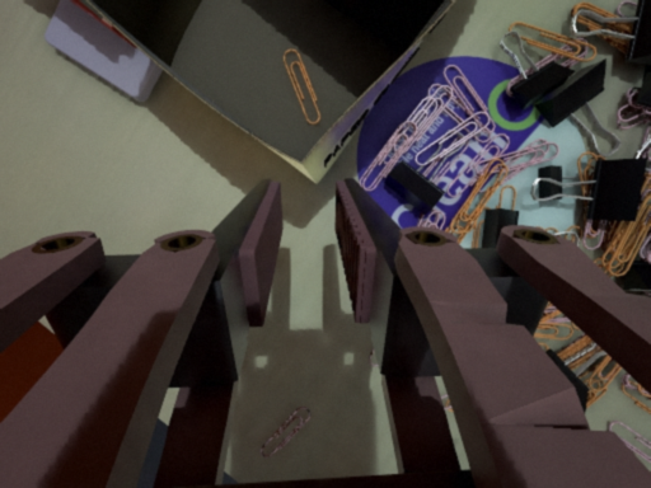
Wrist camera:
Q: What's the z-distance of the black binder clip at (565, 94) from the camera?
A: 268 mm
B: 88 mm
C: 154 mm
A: C: 154 mm
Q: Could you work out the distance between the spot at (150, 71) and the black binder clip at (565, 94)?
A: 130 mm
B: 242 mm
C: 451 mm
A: B: 242 mm
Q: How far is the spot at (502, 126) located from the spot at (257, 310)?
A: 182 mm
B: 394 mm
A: A: 182 mm
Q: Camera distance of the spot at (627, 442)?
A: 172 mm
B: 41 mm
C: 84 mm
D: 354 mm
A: A: 172 mm
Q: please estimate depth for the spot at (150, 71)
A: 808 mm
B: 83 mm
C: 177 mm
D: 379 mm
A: C: 177 mm
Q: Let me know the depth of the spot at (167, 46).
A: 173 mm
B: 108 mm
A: A: 173 mm
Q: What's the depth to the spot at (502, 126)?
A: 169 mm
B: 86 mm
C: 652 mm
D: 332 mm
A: A: 169 mm
